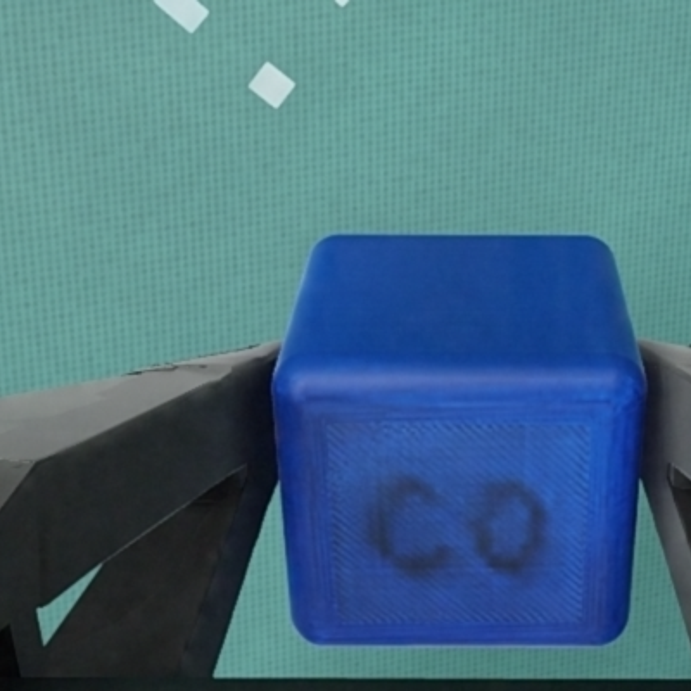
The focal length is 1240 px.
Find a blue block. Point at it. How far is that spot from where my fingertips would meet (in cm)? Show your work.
Where the fingertips would meet: pixel (459, 398), depth ≈ 15.9 cm
Blue block: pixel (415, 436), depth ≈ 13.3 cm
Ahead = object depth − fingertip depth = 13.3 − 15.9 = -2.6 cm
Right of the fingertips ≈ -0.4 cm
Down from the fingertips ≈ 0.3 cm
Distance = √(ahead² + right² + down²) = √((-2.6)² + (-0.4)² + 0.3²) = 2.6 cm
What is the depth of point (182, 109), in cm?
22.9
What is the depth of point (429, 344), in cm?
13.5
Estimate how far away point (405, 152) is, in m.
0.24
